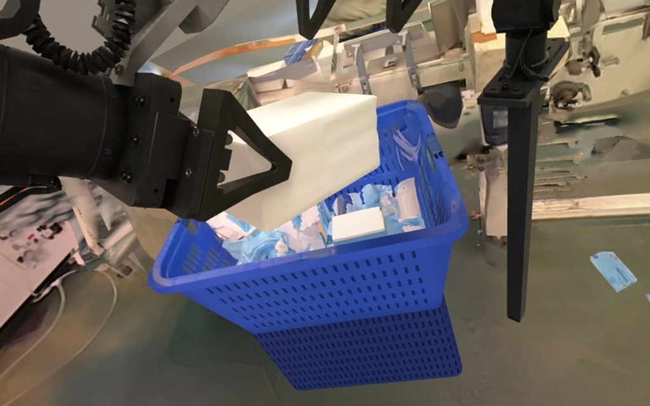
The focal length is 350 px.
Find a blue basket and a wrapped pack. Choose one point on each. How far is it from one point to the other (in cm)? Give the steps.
Blue basket: at (396, 337), depth ≈ 97.5 cm
Wrapped pack: at (410, 203), depth ≈ 95.9 cm
Gap across the image ≈ 37.7 cm
Depth gap = 97.5 - 95.9 = 1.6 cm
Straight-line distance = sqrt(gap across the image^2 + depth gap^2) = sqrt(37.7^2 + 1.6^2) = 37.7 cm
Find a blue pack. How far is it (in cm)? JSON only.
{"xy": [607, 267], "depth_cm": 117.8}
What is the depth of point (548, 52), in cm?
62.0
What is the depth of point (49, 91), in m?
0.153
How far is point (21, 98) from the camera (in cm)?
14.5
